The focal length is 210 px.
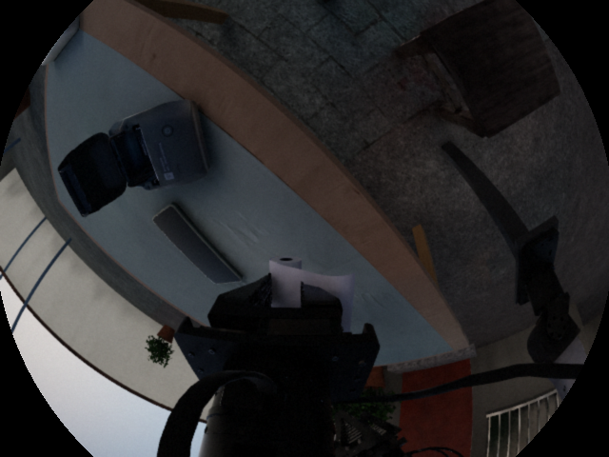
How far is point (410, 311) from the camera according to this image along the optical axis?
330 millimetres

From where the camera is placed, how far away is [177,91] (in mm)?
156

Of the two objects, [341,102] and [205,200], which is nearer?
[205,200]

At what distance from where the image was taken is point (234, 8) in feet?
1.273

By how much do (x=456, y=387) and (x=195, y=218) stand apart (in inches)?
12.83

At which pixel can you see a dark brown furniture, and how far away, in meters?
(497,102), 0.248 meters

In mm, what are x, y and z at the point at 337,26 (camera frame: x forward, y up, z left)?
(410, 574, -93)

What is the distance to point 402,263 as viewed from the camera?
0.829 ft

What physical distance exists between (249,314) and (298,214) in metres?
0.147

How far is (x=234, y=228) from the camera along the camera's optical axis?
0.270 m

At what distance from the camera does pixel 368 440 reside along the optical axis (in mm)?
164

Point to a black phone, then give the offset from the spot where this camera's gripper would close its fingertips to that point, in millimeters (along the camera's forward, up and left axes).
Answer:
(168, 222), offset (87, 56, 187)

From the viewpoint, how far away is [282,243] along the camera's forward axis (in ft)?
0.886

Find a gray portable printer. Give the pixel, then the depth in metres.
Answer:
[98,176], 0.171 metres

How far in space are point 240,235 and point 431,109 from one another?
2.161ft

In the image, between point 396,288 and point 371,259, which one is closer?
point 371,259

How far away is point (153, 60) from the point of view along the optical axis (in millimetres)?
131

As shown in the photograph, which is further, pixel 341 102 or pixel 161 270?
pixel 341 102

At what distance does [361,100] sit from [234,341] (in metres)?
0.678

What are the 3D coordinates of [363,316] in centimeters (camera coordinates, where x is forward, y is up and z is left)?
(36.5, -16.4, -10.9)
